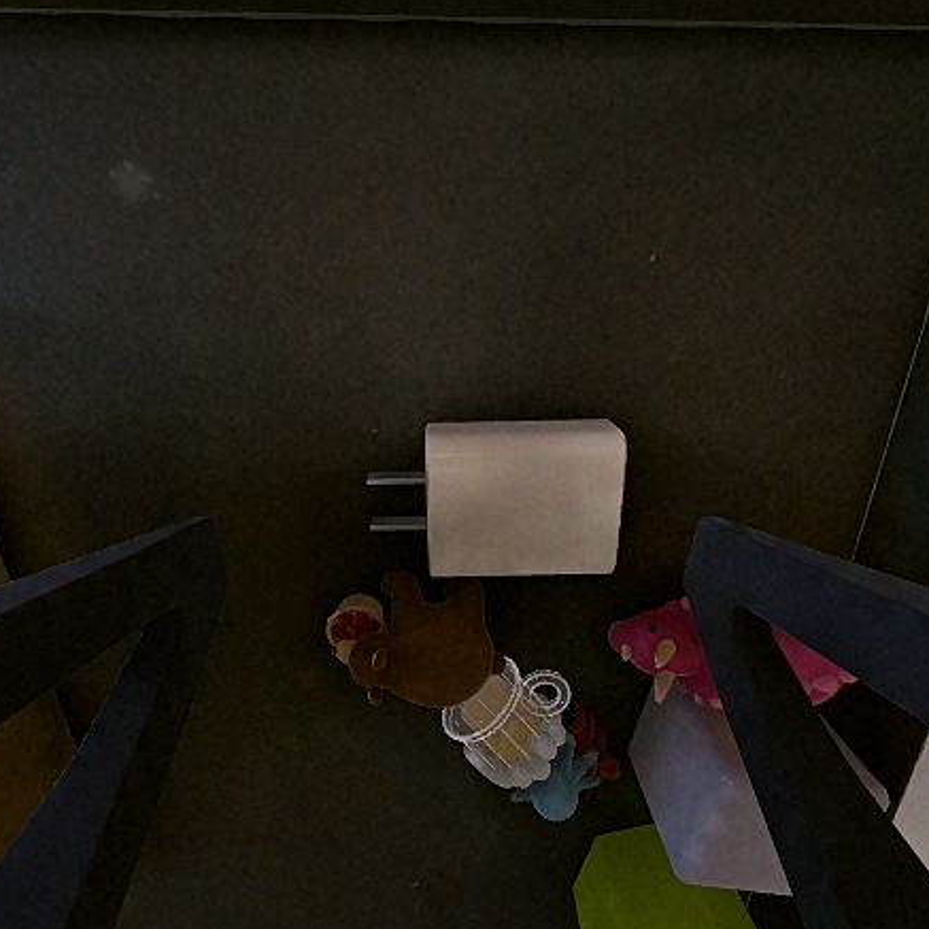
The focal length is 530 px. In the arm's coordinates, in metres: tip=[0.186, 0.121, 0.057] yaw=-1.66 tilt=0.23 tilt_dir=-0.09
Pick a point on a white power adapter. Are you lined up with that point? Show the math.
White power adapter: at (555, 517)
Spot straight below the gripper: (453, 493)
Gap right in the picture ≈ 0.023 m
Gap up in the picture ≈ -0.006 m
Picture right, in the arm's axes = (cos(yaw), sin(yaw)) = (cos(-1.66), sin(-1.66)) = (-0.089, -0.996)
Picture up, in the arm's axes = (-sin(yaw), cos(yaw)) = (0.996, -0.089)
Move = gap right * picture right + gap up * picture up = 0.023 * (-0.089, -0.996) + (-0.006) * (0.996, -0.089) = (-0.008, -0.022) m
Goal = tip + move = (0.186, 0.121) + (-0.008, -0.022) = (0.178, 0.099) m
Length of the move = sqrt((-0.008)^2 + (-0.022)^2) = 0.023 m
Lined up (within 0.02 m)? 0.023 >= 0.02, so no
